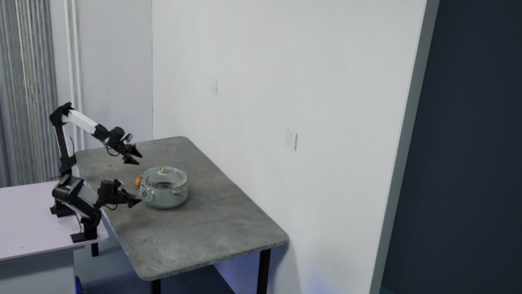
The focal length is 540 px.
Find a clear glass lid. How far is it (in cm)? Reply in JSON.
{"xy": [174, 177], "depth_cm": 284.8}
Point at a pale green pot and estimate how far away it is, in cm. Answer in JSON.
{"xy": [176, 193], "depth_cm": 281.3}
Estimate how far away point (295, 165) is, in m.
2.566
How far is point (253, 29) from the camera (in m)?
2.724
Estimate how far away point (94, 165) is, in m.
3.243
